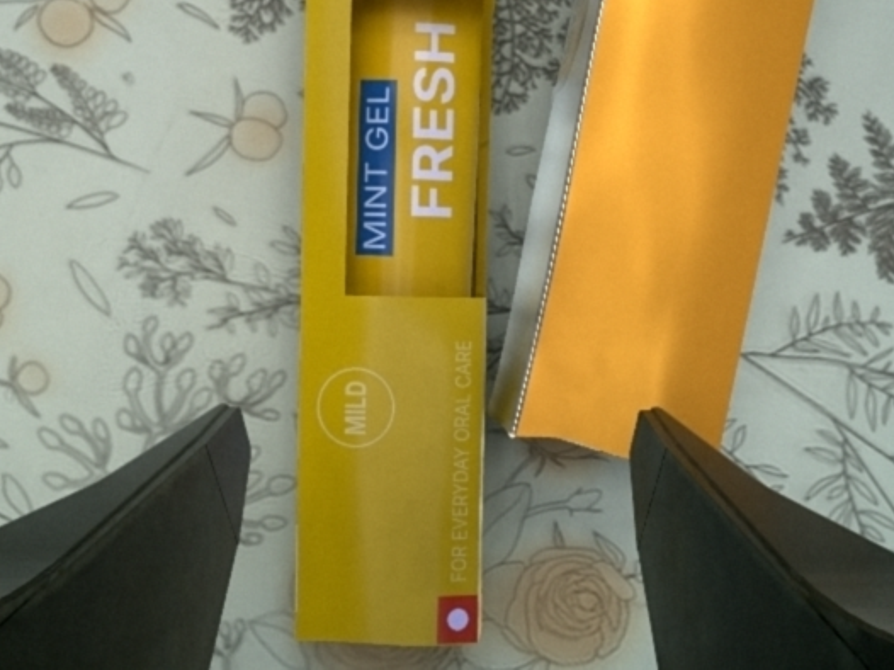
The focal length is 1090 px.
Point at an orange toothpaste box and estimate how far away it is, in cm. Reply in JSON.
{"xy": [667, 298], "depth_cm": 19.0}
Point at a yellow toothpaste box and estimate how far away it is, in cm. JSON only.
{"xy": [383, 580], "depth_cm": 20.4}
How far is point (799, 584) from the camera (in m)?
0.084
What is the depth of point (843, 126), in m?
0.242
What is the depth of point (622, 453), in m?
0.190
